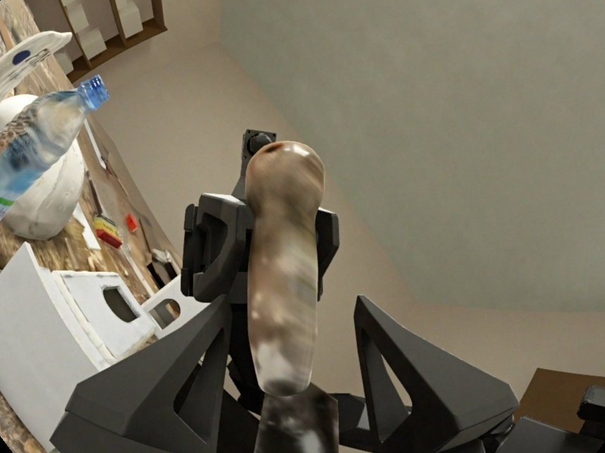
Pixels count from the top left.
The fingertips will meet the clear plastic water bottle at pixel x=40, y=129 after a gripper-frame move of 214 millimeters to the left, 96 millimeters up and 70 millimeters forward.
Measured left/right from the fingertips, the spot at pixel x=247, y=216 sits 30 millimeters to the left.
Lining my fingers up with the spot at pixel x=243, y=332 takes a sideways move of 58 millimeters to the left.
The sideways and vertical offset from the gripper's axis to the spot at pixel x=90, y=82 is 187 millimeters to the left and 128 millimeters up.
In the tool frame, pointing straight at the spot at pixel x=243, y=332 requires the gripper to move down.
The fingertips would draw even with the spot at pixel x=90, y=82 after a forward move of 118 millimeters.
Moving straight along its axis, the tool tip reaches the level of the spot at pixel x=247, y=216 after 70 millimeters.
